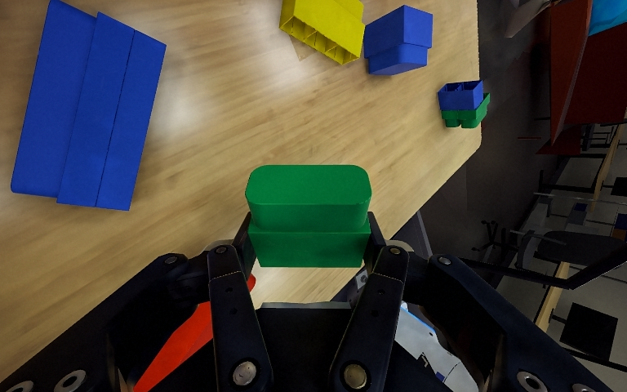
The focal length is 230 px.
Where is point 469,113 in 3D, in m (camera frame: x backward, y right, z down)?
(-0.425, 0.287, -0.152)

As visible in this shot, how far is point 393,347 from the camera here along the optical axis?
2.54 inches

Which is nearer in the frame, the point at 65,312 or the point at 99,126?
the point at 99,126

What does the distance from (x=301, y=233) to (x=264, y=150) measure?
0.168m

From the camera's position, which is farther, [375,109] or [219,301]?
[375,109]

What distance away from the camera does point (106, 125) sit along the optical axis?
15.8cm

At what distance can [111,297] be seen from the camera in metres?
0.076

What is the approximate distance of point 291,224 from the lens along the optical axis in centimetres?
11.4

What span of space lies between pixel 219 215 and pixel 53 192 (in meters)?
0.119

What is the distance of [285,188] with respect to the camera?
11.0 centimetres

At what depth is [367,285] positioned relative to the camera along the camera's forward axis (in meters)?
0.076

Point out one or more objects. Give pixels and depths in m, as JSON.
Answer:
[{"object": "green toy brick", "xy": [289, 208], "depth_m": 0.105}, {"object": "blue toy brick", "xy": [118, 168], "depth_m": 0.166}]

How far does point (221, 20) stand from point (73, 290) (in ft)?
0.868

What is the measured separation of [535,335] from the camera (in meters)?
0.064

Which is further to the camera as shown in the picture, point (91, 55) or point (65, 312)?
point (65, 312)

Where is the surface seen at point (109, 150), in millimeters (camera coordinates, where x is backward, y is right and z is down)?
(-161, -142, -32)

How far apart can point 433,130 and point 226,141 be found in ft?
1.328

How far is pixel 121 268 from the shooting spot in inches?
7.97
